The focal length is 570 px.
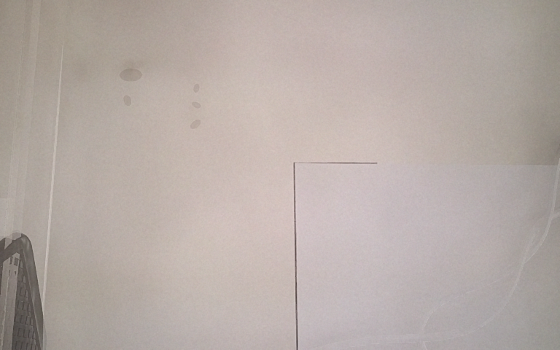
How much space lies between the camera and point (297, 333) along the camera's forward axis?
0.194 ft
